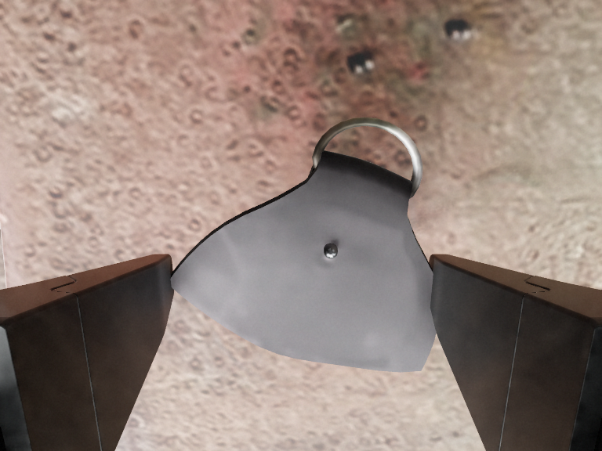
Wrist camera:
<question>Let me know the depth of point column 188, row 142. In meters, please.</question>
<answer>0.185 meters</answer>
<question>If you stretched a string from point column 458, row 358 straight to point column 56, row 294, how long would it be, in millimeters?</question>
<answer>79 millimeters</answer>
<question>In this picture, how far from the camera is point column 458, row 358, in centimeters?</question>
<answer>13.8 centimeters</answer>
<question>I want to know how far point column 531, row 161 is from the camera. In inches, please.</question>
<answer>7.3 inches</answer>
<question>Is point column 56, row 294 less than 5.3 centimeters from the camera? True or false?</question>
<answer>false</answer>
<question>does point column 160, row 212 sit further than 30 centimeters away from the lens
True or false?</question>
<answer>false</answer>
